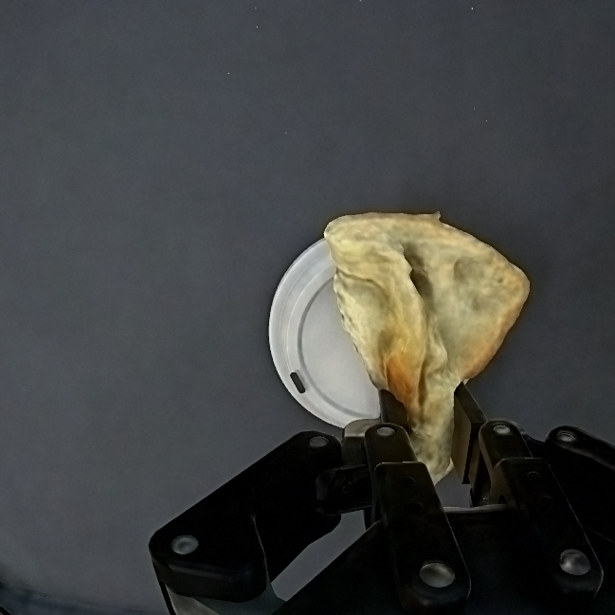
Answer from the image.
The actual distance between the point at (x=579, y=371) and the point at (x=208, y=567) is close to 198 millimetres.
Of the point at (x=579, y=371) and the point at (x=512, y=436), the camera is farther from the point at (x=579, y=371).
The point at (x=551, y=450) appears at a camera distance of 109 millimetres.
